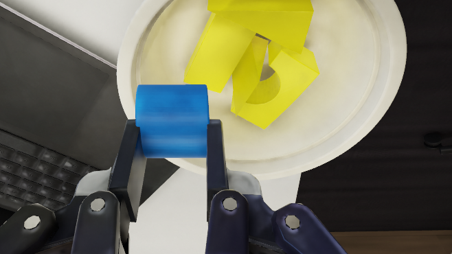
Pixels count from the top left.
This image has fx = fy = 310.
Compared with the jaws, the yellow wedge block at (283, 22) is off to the right.
